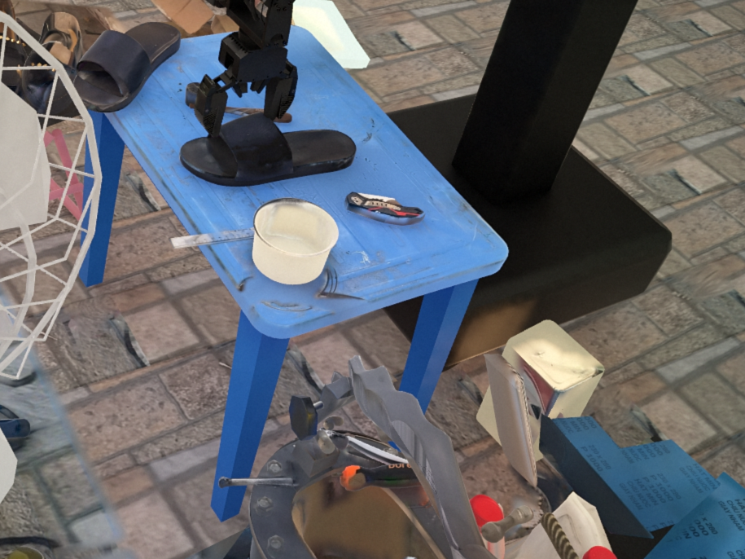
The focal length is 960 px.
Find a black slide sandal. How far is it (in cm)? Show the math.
Position in the image: (222, 160)
Edges: (260, 111), (272, 181)
Span in pixels = √((272 − 260)² + (181 − 111)²) = 71 px
Physical span ≈ 10.8 cm
Distance = focal length × physical span / span in pixels = 960 × 10.8 / 71 = 146.0 cm
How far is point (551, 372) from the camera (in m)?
1.691
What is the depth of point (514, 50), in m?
1.750
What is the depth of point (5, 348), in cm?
71.0
